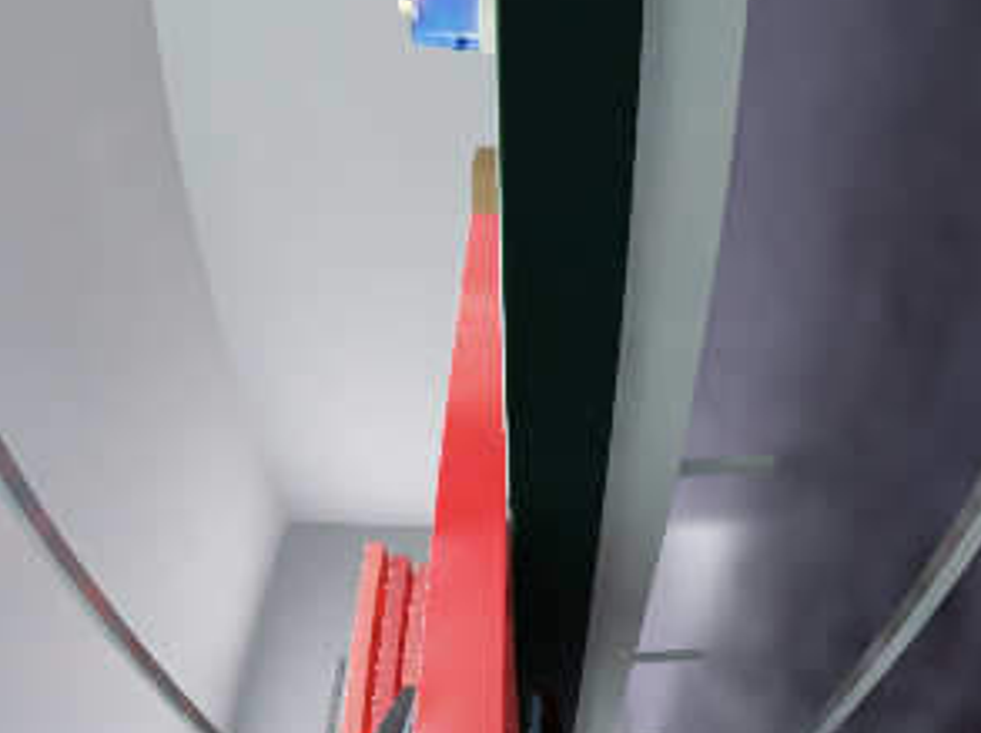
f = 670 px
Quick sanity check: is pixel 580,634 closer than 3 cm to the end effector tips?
No.
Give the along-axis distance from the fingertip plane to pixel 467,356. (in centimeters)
6.1 cm.
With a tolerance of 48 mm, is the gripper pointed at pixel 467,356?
No.
